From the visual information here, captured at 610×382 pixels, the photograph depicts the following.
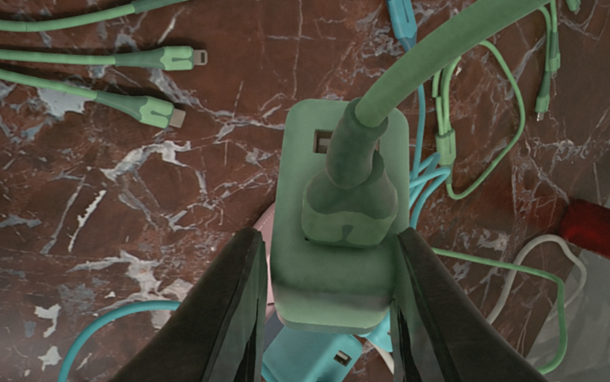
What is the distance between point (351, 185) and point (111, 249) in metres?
0.210

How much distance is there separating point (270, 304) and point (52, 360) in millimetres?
108

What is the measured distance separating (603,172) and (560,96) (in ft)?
0.509

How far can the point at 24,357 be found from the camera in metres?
0.244

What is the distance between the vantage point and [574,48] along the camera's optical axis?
0.434 m

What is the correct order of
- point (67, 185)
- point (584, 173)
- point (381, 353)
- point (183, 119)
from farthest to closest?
point (584, 173) > point (381, 353) > point (183, 119) > point (67, 185)

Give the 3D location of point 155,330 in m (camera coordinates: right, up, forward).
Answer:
(-0.080, -0.075, 0.281)

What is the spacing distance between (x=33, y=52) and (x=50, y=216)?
70 mm

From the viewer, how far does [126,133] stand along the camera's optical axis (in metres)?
0.237

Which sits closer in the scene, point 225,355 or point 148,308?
point 225,355

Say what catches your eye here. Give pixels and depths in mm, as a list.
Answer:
- white power cord [573, 295]: 612 mm
- teal charging cable [399, 9]: 294 mm
- green charging cable [441, 137]: 349 mm
- red spray bottle [590, 234]: 496 mm

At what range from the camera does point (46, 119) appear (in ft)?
0.710

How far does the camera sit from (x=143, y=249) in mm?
261

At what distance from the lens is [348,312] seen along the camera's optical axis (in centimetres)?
10.4

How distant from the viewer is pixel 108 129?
0.232 meters

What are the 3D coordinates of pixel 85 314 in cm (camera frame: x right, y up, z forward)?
(-10.6, -6.0, 25.5)

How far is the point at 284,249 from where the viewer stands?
9.3cm

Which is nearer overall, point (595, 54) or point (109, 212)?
point (109, 212)
